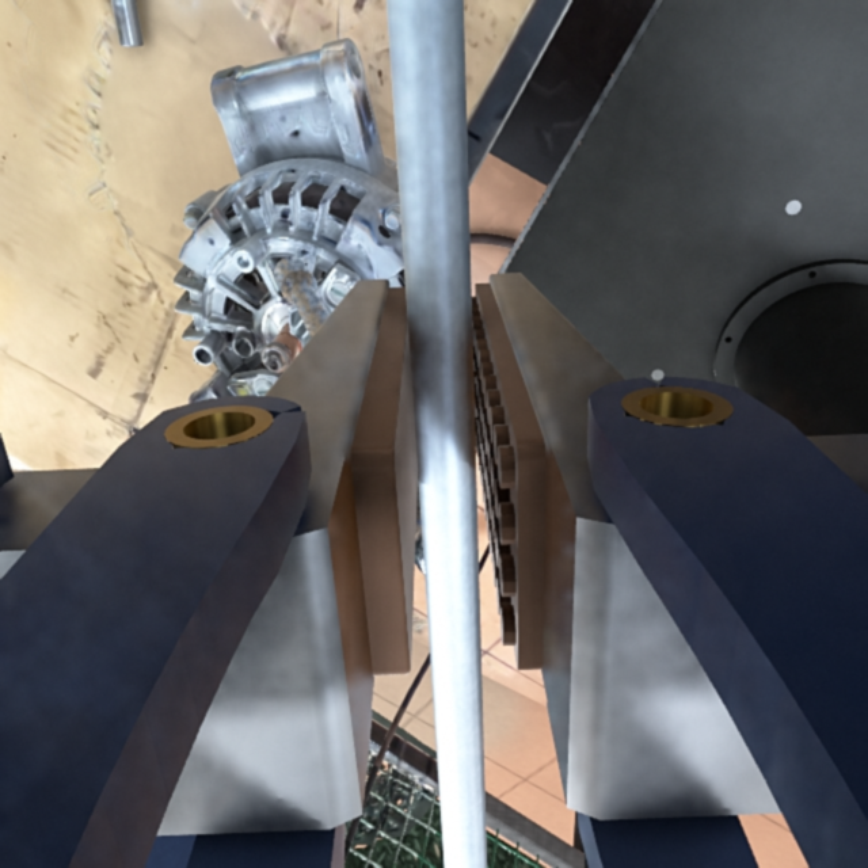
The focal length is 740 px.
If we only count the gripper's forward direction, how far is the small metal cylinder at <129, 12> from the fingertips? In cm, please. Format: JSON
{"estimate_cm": 33.3}

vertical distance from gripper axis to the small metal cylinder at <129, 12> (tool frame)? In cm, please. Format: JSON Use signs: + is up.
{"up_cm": 7.7}

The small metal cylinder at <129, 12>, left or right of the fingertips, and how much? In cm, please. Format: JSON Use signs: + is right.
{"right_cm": -15.5}

